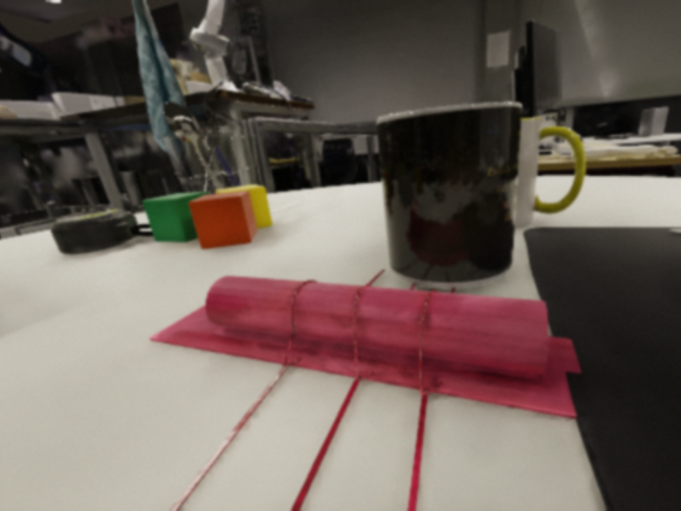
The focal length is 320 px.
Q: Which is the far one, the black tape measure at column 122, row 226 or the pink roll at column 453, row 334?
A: The black tape measure
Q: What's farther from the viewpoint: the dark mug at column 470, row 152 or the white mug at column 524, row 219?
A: The white mug
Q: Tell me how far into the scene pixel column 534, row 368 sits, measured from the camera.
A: 10cm
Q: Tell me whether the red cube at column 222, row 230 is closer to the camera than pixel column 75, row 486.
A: No
